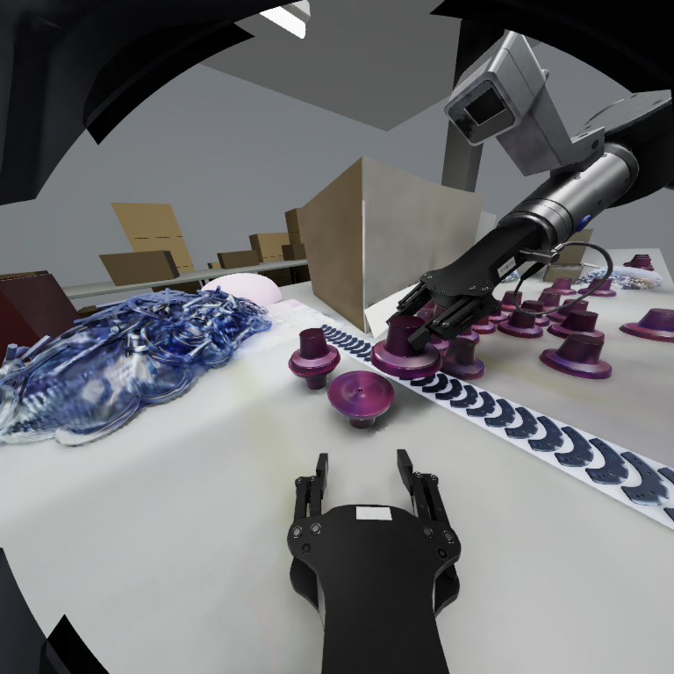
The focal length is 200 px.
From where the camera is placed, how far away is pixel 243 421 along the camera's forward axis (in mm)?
267

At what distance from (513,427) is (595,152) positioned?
26.7 centimetres

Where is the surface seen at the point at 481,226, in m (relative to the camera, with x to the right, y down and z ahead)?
(0.821, -0.627, 1.118)

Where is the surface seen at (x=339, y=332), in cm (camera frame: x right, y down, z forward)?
(0.6, -1.2, 49.7)

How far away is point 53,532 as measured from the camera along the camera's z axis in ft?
0.565

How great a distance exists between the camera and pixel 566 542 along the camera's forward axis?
143mm

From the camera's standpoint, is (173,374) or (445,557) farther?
(173,374)

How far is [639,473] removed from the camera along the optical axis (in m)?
0.176

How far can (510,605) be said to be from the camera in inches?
4.76

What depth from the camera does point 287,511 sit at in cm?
17.3

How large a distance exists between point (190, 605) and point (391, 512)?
0.150 m

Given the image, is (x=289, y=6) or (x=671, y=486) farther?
(x=289, y=6)

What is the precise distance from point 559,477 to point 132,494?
407 mm

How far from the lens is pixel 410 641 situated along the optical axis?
0.231 feet

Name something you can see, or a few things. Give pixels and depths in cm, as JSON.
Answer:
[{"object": "white backing strip", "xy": [599, 462], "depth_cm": 18.6}, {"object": "large cardboard carton", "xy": [370, 234], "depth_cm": 38.6}]

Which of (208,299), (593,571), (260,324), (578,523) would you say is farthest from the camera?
(260,324)

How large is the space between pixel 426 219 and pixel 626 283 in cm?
70.5

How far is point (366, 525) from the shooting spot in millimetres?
110
